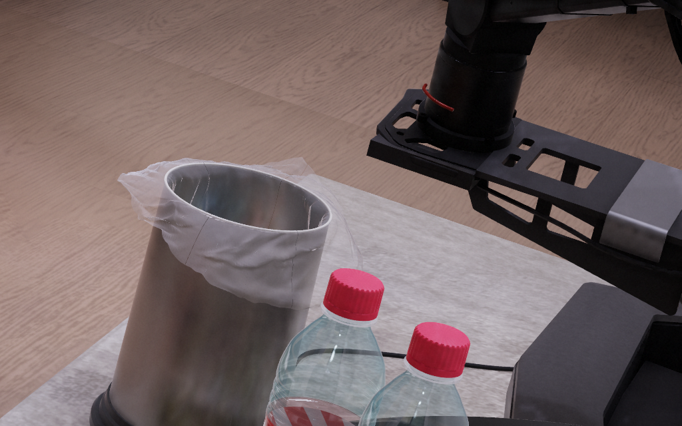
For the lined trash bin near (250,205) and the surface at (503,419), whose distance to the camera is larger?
the lined trash bin near (250,205)
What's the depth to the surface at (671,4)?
1.48 m
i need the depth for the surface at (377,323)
2.72 m
